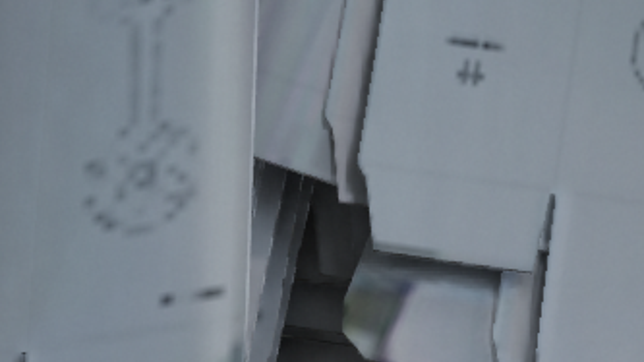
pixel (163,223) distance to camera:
1.26 m
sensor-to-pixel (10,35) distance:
1.31 m
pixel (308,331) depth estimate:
1.33 m
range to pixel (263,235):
1.33 m
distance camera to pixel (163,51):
1.29 m
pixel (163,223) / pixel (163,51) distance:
0.05 m
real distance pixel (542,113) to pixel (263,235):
0.08 m
